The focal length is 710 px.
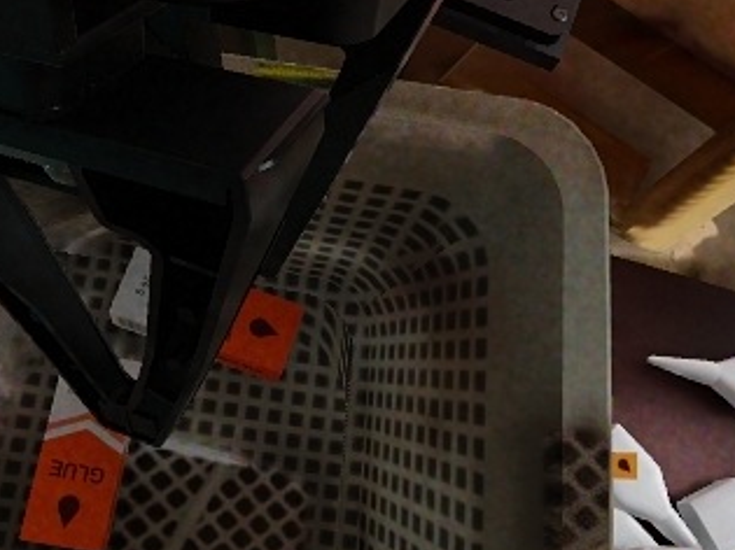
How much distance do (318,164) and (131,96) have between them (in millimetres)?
78

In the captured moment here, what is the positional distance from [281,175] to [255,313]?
0.294m

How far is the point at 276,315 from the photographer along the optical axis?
1.182 feet

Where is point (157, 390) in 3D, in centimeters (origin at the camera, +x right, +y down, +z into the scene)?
(-3.7, 2.0, 11.7)

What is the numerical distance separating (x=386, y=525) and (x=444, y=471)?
0.058 metres

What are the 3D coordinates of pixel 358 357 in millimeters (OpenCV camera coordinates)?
(-8, 46, 387)

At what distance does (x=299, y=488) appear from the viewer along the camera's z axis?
1.163 ft

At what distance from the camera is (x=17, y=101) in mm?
64

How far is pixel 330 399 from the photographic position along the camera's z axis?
1.232 feet

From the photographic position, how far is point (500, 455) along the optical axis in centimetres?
24.8

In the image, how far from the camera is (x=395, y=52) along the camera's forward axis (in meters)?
0.136

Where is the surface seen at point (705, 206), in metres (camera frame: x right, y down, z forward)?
(0.295, -0.056, 0.720)

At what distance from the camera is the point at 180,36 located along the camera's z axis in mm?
145

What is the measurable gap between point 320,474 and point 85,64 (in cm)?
31.7

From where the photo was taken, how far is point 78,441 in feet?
1.025

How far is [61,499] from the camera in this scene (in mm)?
301
